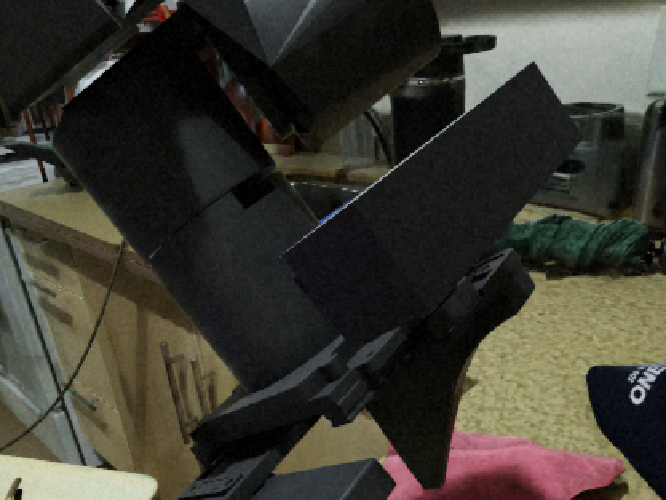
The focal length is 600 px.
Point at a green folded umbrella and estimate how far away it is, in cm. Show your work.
Location: (559, 242)
Edges: (629, 271), (634, 220)
Span in the image = sqrt((634 - 629)^2 + (271 - 220)^2) = 51 px
True span ≈ 5.5 cm
Depth = focal length * true span / span in the image = 600 * 5.5 / 51 = 64.7 cm
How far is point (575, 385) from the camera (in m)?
0.49
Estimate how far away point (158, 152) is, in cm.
17.7
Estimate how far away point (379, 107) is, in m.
1.29
